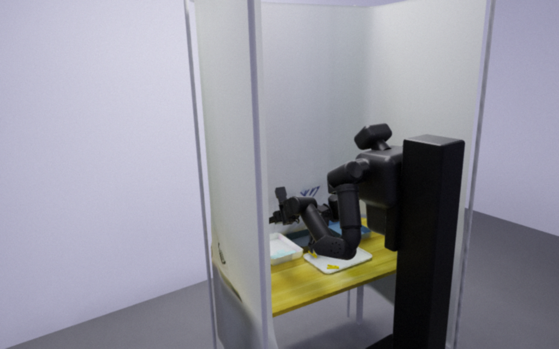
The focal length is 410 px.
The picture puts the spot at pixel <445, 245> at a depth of 160 centimetres.
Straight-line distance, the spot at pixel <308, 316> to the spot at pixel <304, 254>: 93 centimetres.
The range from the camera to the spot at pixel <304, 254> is 212 centimetres.
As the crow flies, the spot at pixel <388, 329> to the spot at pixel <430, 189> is 152 centimetres.
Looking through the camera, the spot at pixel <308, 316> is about 285 centimetres away.
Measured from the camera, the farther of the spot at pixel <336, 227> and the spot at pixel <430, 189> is the spot at pixel <336, 227>.
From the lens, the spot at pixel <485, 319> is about 276 centimetres away.
